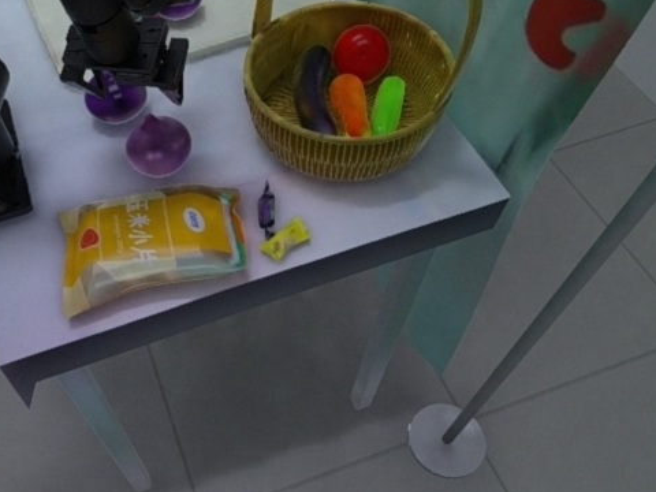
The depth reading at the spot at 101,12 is 0.56 meters.
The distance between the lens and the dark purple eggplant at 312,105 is 0.78 meters.
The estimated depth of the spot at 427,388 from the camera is 1.43 meters.
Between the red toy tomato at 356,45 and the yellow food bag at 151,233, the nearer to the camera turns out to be the yellow food bag.
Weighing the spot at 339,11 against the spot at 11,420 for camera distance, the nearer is the spot at 339,11.
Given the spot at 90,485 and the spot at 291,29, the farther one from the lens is the spot at 90,485.
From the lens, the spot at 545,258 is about 1.67 meters away.
